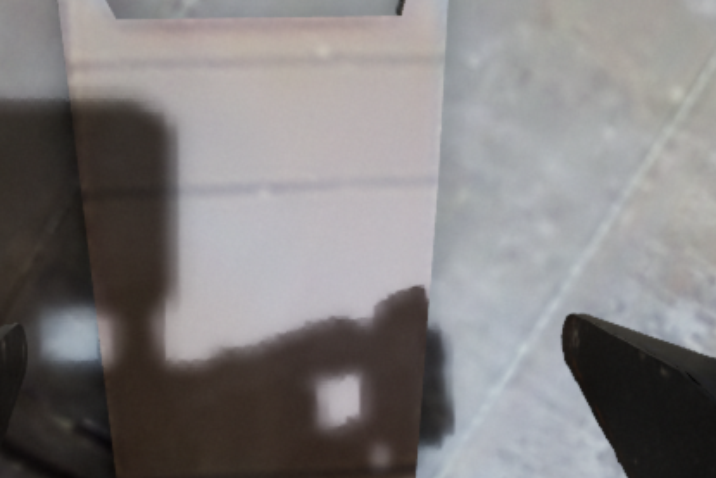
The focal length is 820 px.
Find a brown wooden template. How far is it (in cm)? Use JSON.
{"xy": [271, 230], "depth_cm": 18.0}
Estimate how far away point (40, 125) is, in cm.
18.0
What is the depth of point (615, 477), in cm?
19.3
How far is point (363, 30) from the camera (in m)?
0.177
